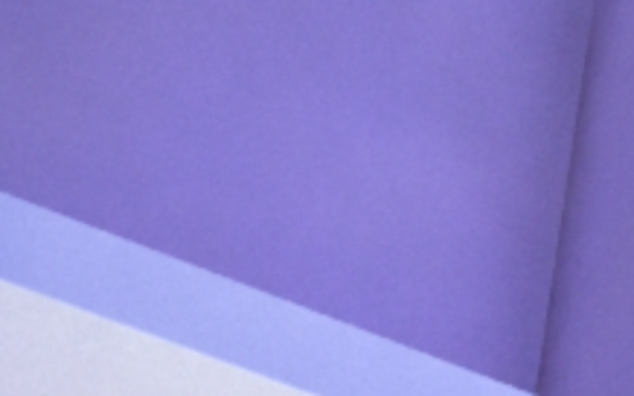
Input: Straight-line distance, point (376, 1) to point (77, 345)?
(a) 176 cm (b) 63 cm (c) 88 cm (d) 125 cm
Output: c
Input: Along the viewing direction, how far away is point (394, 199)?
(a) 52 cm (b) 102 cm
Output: b
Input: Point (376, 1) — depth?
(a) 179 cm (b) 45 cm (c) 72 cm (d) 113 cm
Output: d
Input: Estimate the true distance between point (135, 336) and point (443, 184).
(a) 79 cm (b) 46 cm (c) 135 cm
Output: a
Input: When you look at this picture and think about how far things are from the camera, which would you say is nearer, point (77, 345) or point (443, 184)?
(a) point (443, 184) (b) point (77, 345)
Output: b
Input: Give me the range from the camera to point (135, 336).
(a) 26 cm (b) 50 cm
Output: a
